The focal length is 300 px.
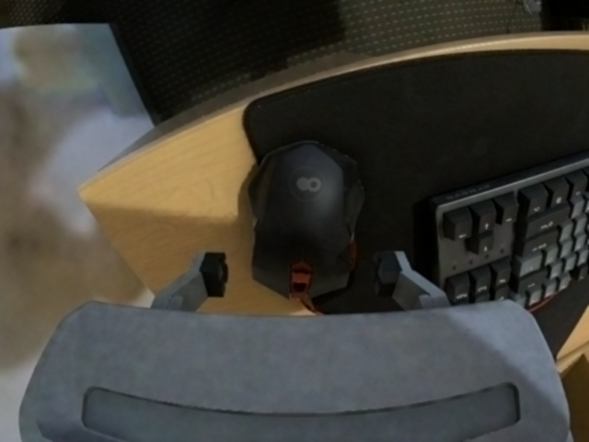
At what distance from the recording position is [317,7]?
28.18 inches

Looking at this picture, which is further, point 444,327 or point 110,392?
point 444,327

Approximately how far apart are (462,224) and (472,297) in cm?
7.6

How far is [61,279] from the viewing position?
421 mm

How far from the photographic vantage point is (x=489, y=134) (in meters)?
0.161

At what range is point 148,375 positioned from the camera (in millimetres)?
79

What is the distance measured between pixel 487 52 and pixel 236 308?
0.273 m

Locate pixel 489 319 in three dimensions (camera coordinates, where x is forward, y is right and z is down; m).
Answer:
(0.094, 0.076, 0.039)

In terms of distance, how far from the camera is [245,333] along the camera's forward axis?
0.095m

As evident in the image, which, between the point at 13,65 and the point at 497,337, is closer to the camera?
the point at 497,337

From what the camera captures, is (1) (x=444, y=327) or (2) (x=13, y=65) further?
(2) (x=13, y=65)

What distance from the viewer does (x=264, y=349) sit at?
0.295ft

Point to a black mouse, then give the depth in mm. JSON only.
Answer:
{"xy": [314, 218], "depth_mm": 152}

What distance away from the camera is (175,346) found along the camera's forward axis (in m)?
0.089

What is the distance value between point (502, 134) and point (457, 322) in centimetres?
14.0

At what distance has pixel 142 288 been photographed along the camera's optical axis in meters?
0.641

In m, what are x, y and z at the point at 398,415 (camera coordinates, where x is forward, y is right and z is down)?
(0.071, 0.031, 0.058)

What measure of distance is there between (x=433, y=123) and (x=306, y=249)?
106 mm
